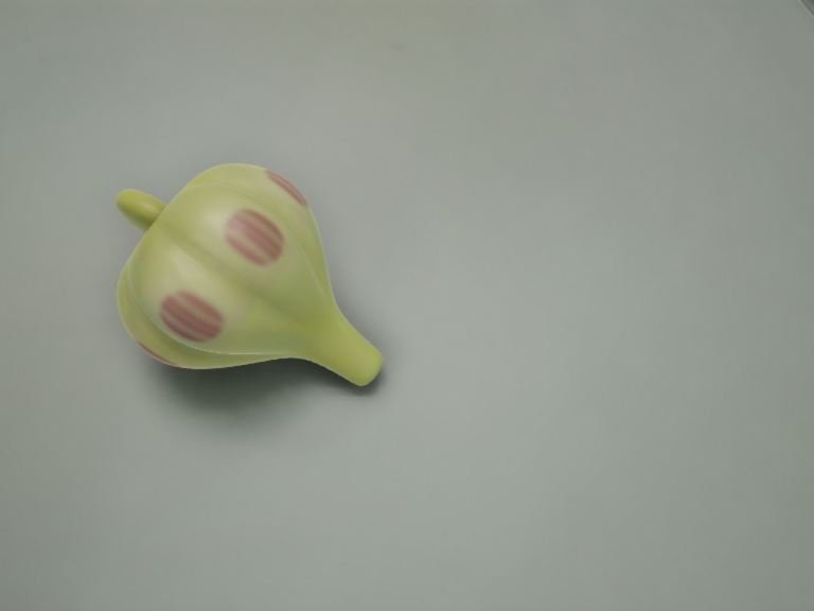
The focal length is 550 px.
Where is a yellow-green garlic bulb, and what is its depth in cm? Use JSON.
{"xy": [259, 287], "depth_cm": 13.4}
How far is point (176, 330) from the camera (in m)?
0.131
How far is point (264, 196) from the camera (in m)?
0.140
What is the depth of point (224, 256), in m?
0.128
